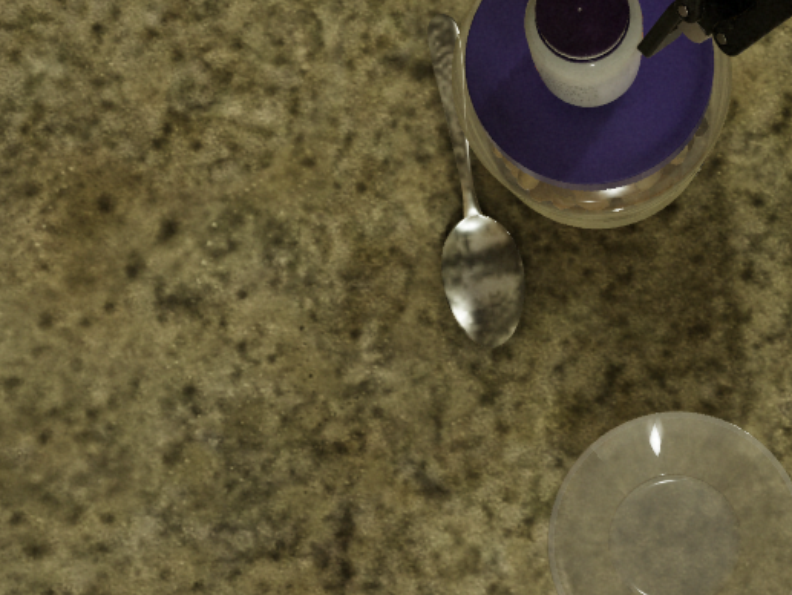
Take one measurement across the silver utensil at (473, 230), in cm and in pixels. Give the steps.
Real span ≈ 17.2 cm
Edges: (431, 19), (497, 346)
Span in pixels = √((497 − 431)² + (346 − 19)²) = 334 px
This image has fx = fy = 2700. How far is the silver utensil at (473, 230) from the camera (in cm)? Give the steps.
Depth = focal length × real span / span in pixels = 2700 × 17.2 / 334 = 139.0 cm
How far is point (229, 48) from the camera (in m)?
1.393
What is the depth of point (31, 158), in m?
1.384
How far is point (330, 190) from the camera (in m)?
1.381
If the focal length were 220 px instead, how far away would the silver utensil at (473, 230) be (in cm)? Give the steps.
Depth = focal length × real span / span in pixels = 220 × 17.2 / 334 = 11.3 cm
